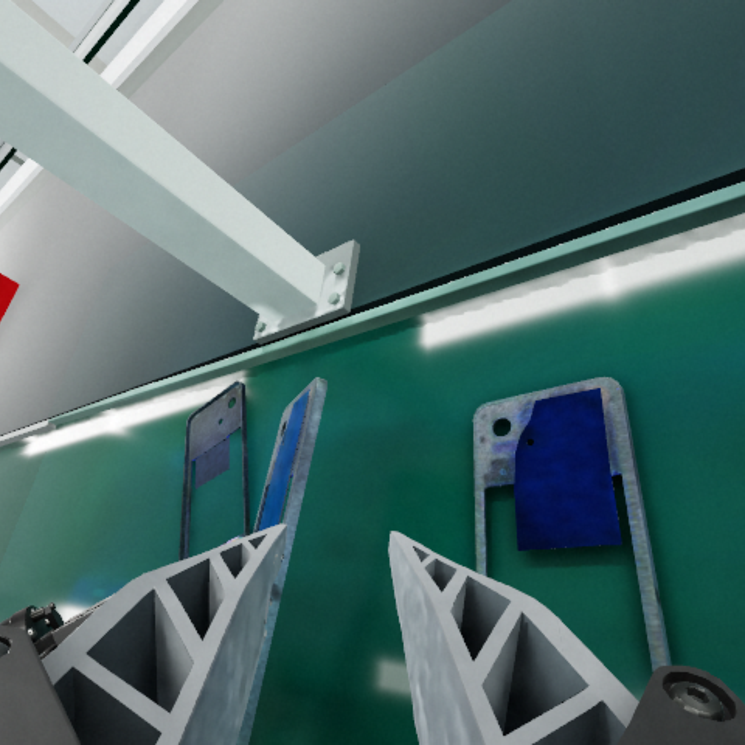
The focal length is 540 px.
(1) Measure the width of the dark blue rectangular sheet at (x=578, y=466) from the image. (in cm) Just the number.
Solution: 4.3
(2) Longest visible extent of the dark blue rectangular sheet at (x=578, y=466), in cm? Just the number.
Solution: 7.4
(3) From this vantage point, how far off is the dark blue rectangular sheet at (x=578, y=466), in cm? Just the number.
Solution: 25.0
